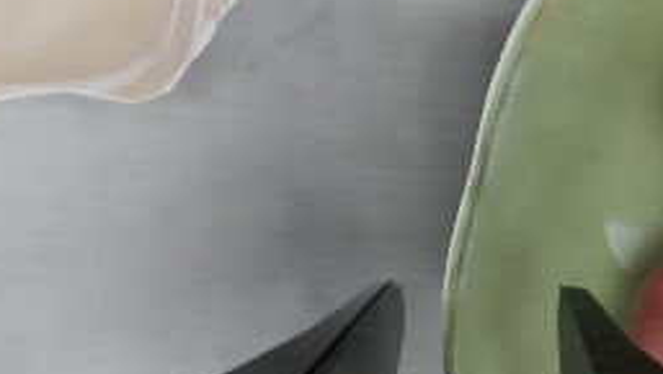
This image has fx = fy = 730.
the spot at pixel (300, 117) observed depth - 0.179m
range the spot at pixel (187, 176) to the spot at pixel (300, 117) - 0.029m
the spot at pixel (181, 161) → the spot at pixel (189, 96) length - 0.015m
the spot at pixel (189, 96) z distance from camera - 0.173m
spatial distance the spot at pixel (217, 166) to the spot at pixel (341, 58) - 0.038m
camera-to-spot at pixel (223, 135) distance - 0.177m
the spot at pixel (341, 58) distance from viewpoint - 0.177m
